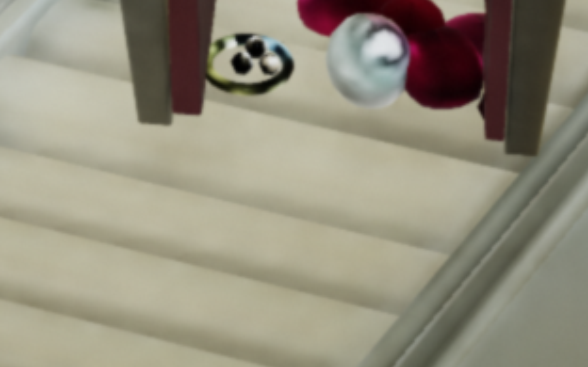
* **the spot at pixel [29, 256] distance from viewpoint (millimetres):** 626
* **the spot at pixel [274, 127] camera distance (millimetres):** 647
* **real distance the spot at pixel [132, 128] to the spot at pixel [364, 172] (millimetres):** 28
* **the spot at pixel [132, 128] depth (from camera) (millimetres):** 648
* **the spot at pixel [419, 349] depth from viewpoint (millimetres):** 606
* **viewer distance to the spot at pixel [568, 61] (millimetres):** 657
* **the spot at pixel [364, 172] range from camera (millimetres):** 638
